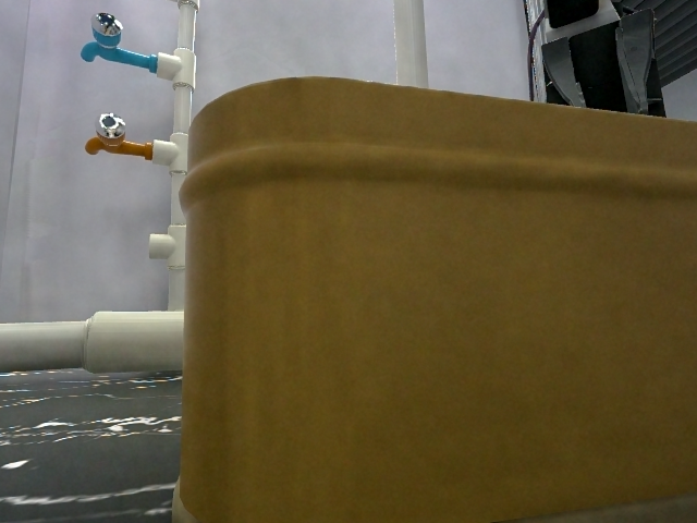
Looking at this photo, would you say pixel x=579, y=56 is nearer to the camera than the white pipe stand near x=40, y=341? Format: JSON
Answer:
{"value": false}
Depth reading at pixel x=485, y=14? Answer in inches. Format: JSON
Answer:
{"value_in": 38.0}
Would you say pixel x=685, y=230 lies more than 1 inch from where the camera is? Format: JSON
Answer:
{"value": true}
